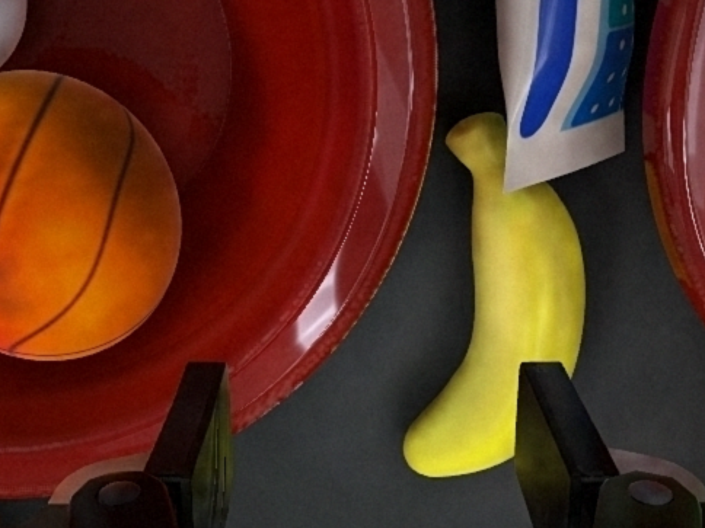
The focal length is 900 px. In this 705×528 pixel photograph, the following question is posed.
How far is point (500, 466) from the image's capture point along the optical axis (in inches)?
10.14

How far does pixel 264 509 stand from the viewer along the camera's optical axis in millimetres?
258

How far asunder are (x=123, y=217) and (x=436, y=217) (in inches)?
3.49

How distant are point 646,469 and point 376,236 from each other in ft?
0.242

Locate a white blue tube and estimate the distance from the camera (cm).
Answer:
(560,44), 18.7 cm

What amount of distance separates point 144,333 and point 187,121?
5.4 cm

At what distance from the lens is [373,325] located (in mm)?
242

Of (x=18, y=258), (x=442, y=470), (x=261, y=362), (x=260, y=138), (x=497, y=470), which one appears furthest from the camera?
(x=497, y=470)

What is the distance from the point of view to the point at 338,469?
0.836ft

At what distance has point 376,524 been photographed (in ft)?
0.857

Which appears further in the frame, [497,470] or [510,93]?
[497,470]

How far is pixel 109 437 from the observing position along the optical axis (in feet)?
0.621

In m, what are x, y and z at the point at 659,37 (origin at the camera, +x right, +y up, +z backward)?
(0.060, 0.044, -0.175)

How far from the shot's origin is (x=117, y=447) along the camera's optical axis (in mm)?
190

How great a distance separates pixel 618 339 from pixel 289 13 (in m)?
0.128

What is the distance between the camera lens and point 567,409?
13.3 cm

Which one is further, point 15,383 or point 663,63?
point 15,383

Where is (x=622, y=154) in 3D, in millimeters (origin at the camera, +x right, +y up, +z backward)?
(70, 28, -231)
